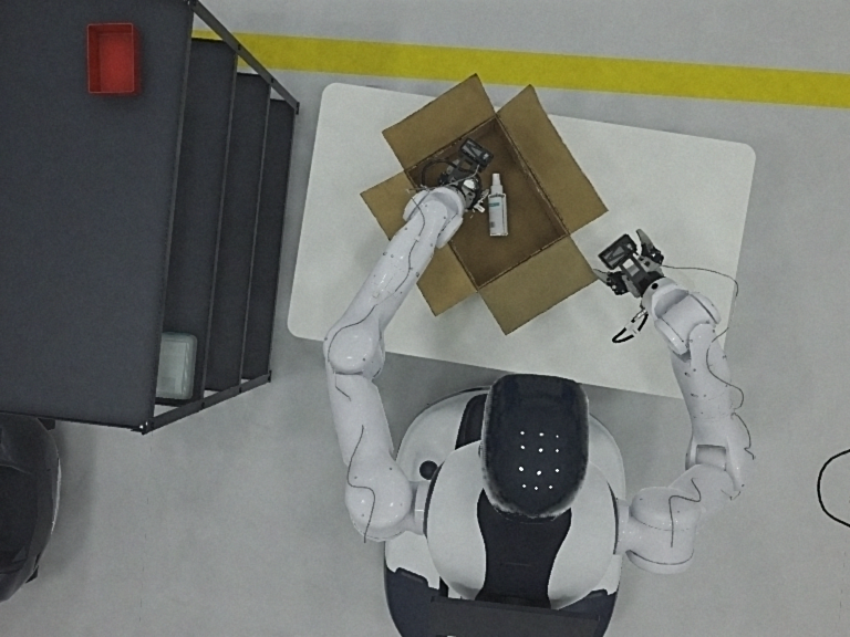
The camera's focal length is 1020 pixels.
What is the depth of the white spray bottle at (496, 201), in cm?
230.3
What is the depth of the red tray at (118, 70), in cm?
184.4
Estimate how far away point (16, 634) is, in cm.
301.7
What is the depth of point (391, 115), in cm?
233.0
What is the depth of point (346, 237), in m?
2.343
